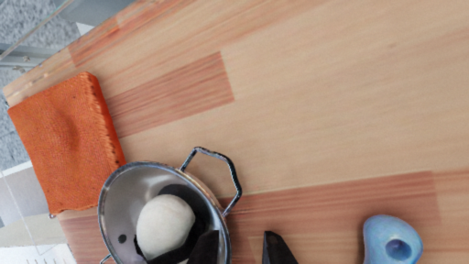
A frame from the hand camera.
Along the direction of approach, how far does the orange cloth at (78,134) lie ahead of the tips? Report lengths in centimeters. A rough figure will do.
roughly 6 cm
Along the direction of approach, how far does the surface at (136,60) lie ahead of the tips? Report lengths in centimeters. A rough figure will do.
roughly 4 cm
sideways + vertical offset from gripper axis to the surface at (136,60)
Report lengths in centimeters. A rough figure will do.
7 cm to the left / 11 cm up
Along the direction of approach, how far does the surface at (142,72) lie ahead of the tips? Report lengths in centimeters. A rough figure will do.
roughly 4 cm
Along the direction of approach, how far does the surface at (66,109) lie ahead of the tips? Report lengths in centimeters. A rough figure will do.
roughly 5 cm
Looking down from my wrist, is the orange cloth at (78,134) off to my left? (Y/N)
Y
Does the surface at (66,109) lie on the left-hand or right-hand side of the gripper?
left
